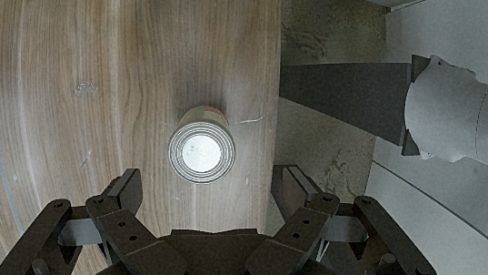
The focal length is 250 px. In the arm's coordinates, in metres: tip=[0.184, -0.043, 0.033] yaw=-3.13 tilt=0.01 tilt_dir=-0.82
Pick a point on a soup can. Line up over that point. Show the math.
Soup can: at (191, 146)
Going straight down, the gripper lands at: (211, 143)
Gap right in the picture ≈ -0.019 m
Gap up in the picture ≈ -0.003 m
Picture right, in the arm's axes = (cos(yaw), sin(yaw)) = (cos(-3.13), sin(-3.13)) = (-1.000, -0.012)
Picture up, in the arm's axes = (-sin(yaw), cos(yaw)) = (0.012, -1.000)
Move = gap right × picture right + gap up × picture up = -0.019 × (-1.000, -0.012) + (-0.003) × (0.012, -1.000) = (0.019, 0.003) m
Target = tip + move = (0.184, -0.043) + (0.019, 0.003) = (0.203, -0.040) m
Length of the move = √(0.019² + 0.003²) = 0.019 m
Lined up before moving (within 0.02 m)? 0.019 < 0.02, so yes
